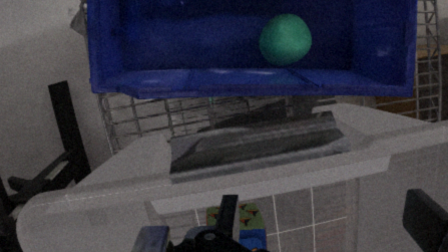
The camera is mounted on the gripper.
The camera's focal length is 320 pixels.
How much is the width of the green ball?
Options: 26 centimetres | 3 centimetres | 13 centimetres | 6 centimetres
6 centimetres
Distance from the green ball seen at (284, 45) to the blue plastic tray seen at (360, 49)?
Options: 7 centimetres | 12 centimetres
12 centimetres
